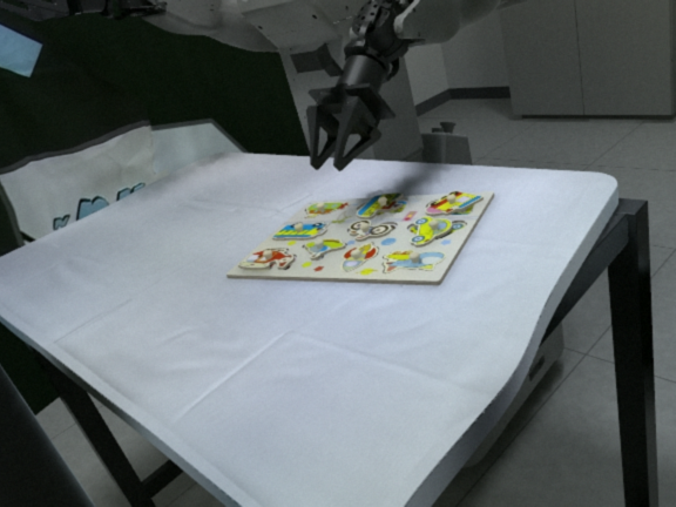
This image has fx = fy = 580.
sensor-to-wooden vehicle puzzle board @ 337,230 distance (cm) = 79
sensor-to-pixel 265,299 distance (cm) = 68
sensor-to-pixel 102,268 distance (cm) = 92
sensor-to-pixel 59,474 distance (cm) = 17
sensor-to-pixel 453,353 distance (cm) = 50
